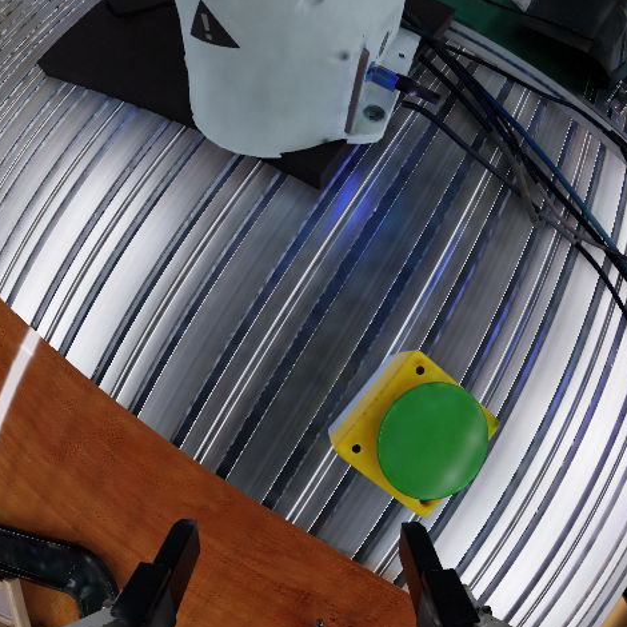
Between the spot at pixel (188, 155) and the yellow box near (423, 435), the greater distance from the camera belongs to the spot at pixel (188, 155).
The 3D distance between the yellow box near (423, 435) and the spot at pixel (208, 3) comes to 0.240 m.
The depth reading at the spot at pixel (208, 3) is 0.149 m.
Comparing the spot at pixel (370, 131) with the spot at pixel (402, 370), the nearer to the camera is the spot at pixel (402, 370).
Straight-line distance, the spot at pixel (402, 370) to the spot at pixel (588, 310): 0.221 m.
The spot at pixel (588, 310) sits 0.291 m from the camera.
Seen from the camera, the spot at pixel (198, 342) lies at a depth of 0.269 m.
